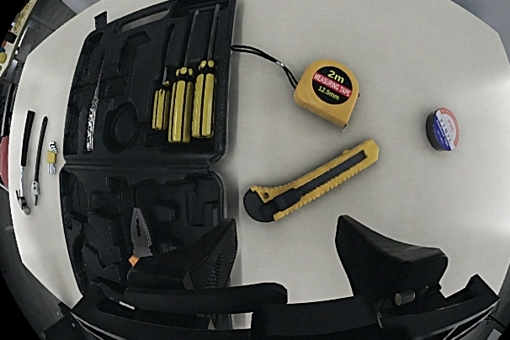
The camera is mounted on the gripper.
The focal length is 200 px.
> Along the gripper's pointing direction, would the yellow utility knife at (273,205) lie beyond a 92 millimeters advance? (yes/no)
No
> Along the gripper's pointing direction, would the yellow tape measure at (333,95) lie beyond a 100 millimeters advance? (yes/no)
No
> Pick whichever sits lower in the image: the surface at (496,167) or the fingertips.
The fingertips
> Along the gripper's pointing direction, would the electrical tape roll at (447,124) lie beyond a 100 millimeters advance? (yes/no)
No
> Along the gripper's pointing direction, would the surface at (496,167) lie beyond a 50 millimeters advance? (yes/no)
Yes
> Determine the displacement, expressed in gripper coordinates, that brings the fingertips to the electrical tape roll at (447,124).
200 millimeters right, 71 millimeters up, 78 millimeters forward
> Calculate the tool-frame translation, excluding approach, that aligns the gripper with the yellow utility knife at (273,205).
9 millimeters left, 15 millimeters down
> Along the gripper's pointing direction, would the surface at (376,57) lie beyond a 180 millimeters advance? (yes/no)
No
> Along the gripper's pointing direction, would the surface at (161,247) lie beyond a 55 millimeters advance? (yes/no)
No
